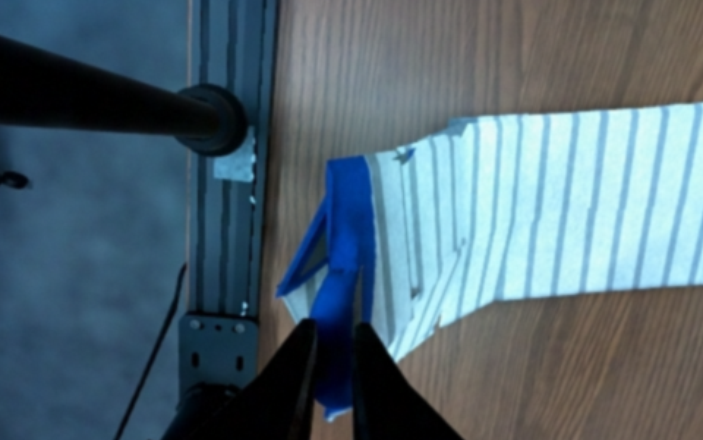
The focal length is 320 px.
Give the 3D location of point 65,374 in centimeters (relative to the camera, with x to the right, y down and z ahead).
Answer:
(-104.2, 56.2, 115.2)

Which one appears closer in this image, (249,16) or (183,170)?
(249,16)

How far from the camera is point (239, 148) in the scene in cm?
25.3

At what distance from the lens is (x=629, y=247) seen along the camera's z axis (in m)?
0.291

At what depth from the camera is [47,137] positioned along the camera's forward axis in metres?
0.960

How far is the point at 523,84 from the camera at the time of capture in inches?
10.41

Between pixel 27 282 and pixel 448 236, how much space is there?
1453 mm

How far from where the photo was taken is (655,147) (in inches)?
10.66

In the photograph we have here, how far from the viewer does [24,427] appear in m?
1.199

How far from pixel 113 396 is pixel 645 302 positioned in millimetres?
1572

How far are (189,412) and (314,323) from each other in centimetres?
25.3

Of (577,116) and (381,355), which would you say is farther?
(577,116)

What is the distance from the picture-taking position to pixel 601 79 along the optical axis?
10.45 inches

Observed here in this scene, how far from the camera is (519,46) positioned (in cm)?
25.8

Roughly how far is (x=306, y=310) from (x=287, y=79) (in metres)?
0.182

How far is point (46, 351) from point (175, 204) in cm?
74.1

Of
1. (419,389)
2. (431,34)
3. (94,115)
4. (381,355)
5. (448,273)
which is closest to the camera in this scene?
(381,355)

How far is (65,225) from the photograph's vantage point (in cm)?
102.4

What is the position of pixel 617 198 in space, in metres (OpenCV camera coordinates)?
(0.235, -0.019, 0.280)

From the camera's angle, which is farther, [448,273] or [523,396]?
[523,396]

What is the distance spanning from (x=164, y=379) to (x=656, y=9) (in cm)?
151.0

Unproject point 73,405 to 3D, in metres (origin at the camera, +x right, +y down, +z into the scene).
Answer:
(-1.038, 0.693, 1.183)

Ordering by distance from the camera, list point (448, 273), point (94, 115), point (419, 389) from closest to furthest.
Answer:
point (94, 115), point (448, 273), point (419, 389)
